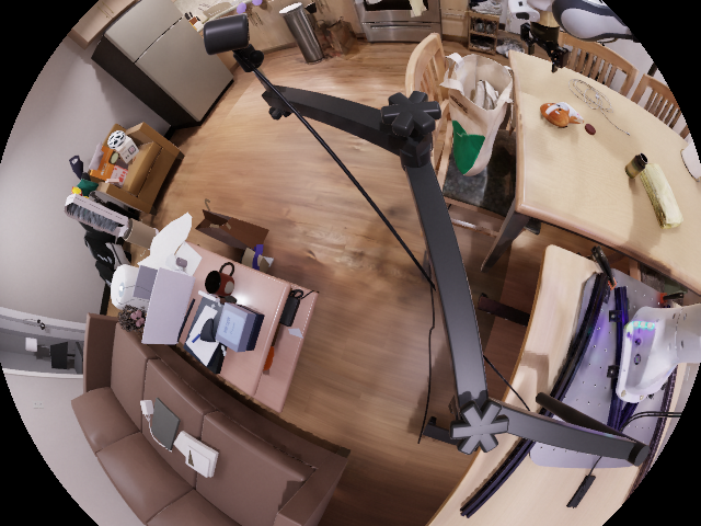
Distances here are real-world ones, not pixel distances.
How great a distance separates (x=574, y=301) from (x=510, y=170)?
0.615 m

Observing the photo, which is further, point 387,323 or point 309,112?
point 387,323

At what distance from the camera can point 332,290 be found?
1.349 metres

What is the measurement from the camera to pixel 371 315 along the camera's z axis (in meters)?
1.262

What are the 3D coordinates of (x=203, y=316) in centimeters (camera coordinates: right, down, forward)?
(-62.3, 22.5, 92.0)

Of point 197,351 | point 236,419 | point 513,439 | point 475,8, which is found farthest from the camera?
point 475,8

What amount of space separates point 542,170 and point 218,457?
1.661 metres

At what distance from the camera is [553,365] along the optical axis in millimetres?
367

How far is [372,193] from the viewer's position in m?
1.427

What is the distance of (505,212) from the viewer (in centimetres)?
77.7

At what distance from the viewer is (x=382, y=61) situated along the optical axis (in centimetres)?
173.9

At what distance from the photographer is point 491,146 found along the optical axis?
681mm

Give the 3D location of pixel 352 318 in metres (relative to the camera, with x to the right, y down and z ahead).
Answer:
(0.009, 0.288, 1.284)

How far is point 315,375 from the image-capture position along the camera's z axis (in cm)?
125.8

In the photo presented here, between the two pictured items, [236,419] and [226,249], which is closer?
[236,419]

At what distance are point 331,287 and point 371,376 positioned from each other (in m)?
0.520

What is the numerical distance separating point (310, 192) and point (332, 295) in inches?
26.63
